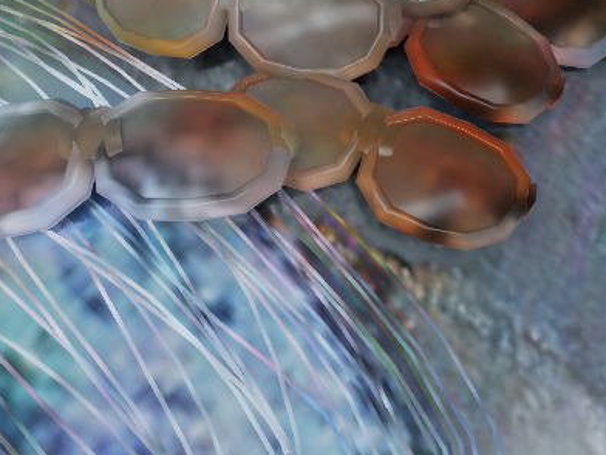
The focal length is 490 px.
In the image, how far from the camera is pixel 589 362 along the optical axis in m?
0.132

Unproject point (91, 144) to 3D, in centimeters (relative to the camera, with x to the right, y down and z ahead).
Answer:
(-5.6, -2.3, 14.2)

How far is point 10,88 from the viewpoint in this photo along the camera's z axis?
0.181 metres

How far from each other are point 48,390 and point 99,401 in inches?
0.57

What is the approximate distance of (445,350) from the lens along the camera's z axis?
5.51 inches

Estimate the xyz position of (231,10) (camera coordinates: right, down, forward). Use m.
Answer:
(-0.021, -0.069, 0.158)

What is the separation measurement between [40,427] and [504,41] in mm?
177

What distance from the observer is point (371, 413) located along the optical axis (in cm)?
12.9

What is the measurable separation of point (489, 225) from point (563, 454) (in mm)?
65

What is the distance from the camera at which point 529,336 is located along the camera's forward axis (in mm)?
137

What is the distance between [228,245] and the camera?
0.487 feet

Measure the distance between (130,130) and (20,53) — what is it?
0.249 feet

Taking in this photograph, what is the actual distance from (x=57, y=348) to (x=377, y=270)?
91mm

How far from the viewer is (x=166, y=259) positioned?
149mm

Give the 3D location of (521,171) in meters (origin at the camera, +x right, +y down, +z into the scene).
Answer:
(0.068, -0.017, 0.141)

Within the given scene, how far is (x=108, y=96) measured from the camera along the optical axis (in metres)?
0.181

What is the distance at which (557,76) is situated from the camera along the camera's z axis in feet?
0.500
